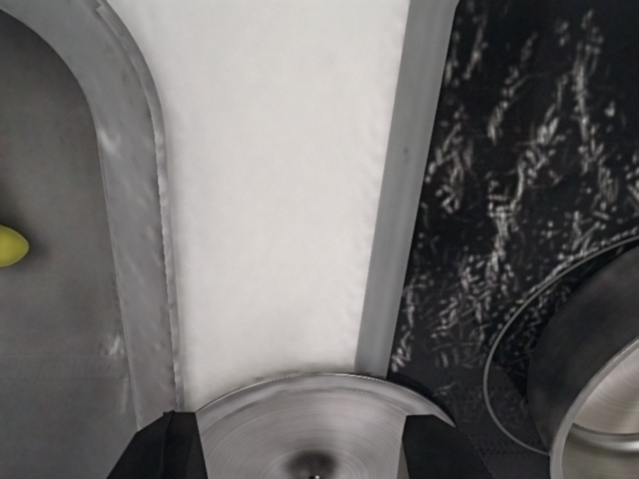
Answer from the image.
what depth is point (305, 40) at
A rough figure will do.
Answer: 4in
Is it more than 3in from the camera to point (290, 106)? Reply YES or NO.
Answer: YES
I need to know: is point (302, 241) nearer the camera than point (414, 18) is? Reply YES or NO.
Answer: NO
